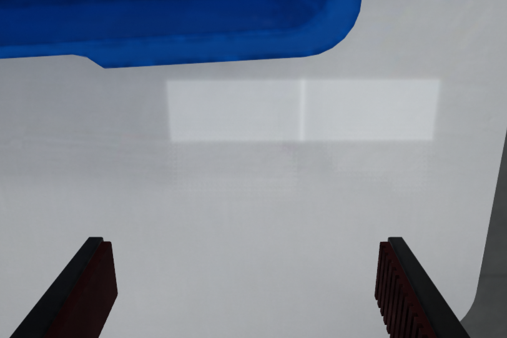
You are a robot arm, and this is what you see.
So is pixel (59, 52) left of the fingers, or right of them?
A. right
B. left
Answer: B. left
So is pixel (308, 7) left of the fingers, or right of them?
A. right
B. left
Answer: A. right
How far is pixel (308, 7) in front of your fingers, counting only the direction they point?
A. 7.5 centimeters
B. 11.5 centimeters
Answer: A. 7.5 centimeters
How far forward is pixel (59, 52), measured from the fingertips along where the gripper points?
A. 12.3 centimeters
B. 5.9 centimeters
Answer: B. 5.9 centimeters
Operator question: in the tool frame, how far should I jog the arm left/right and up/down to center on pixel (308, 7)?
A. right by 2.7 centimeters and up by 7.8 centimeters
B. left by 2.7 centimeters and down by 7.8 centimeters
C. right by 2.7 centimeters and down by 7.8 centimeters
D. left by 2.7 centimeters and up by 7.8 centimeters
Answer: A. right by 2.7 centimeters and up by 7.8 centimeters
